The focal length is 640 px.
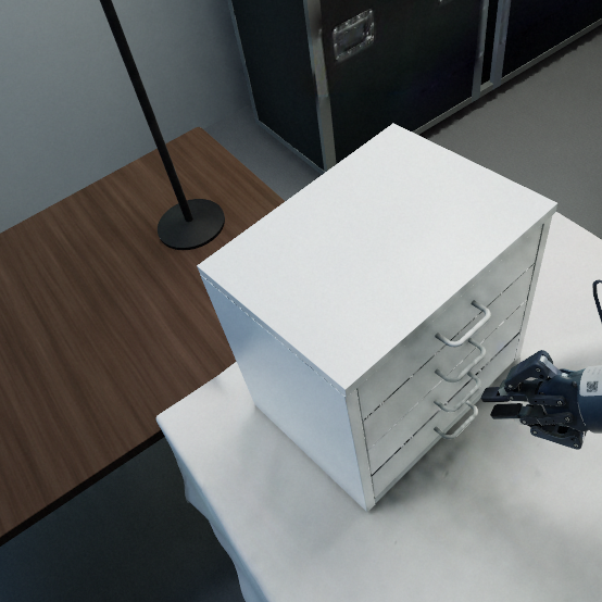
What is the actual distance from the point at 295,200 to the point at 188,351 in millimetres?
457

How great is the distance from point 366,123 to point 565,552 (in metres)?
1.751

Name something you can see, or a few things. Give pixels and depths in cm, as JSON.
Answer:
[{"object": "white drawer cabinet", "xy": [399, 329], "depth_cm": 68.1}]

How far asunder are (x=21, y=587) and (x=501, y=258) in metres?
1.574

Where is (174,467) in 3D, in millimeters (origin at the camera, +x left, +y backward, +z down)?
(367, -1822, 483)

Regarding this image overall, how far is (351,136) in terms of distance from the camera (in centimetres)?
229.2

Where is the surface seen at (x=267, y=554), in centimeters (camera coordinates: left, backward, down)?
(4.7, -89.2, 35.9)

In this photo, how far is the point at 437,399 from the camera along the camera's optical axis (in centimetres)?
86.1

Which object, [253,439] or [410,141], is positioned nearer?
[410,141]

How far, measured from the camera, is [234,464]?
986 millimetres

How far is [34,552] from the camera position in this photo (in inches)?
67.68

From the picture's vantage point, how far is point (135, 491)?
1792 mm

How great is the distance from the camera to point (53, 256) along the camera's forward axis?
1.389 meters

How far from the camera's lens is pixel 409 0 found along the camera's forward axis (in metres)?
2.076

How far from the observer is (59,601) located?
1627 millimetres

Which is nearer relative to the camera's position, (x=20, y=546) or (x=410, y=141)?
(x=410, y=141)

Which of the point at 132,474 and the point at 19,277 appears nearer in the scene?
the point at 19,277

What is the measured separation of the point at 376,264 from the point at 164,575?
1.250 meters
